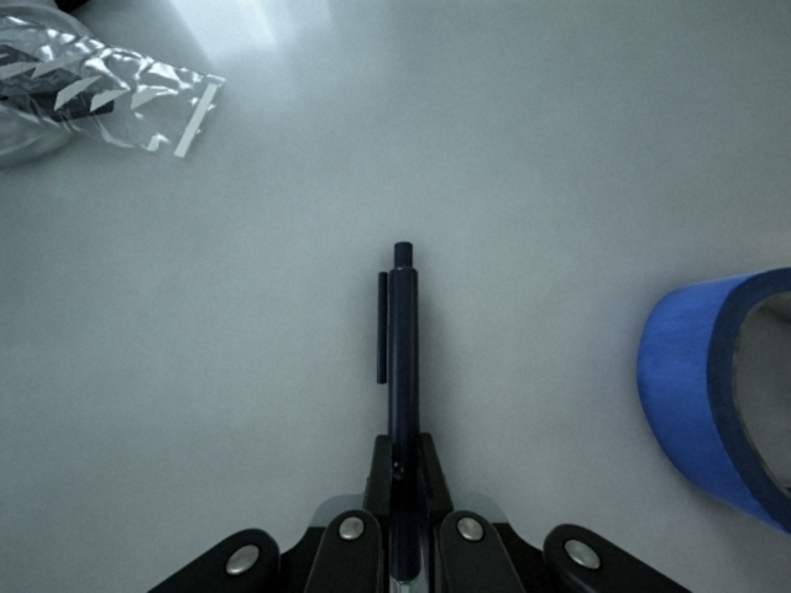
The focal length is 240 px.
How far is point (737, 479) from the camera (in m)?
0.077
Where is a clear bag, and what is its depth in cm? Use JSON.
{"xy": [83, 68], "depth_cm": 11.3}
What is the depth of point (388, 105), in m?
0.129
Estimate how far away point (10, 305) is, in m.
0.112
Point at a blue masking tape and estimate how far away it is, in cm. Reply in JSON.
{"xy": [677, 393], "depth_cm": 8.8}
